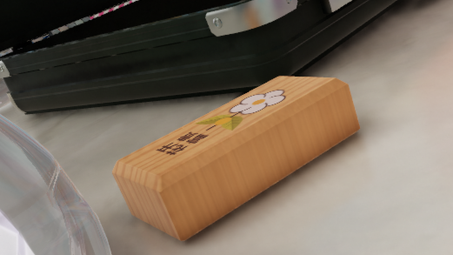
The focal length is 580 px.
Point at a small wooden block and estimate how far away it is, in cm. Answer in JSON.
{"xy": [191, 171], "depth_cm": 13.2}
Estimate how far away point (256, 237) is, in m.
0.126
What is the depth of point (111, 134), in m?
0.244
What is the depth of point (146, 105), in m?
0.271
